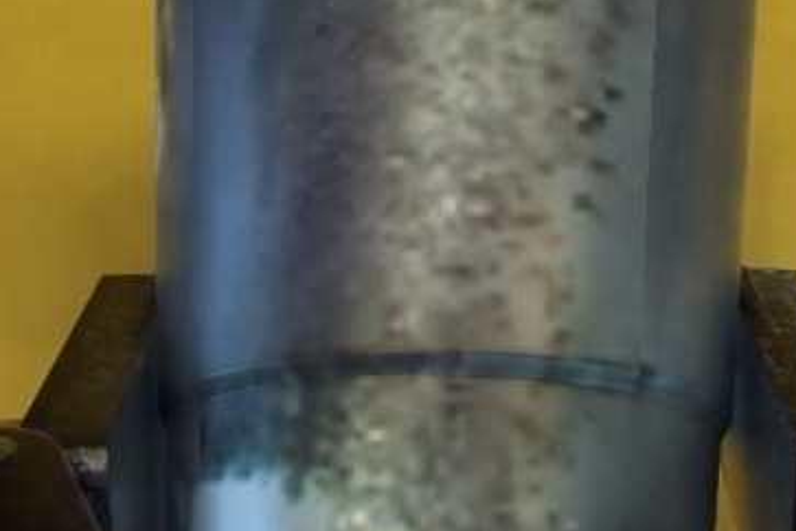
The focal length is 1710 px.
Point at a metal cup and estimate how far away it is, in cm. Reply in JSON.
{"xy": [465, 387], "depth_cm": 13.5}
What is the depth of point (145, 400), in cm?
14.7
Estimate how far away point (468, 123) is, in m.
0.140
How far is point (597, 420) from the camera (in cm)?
13.7
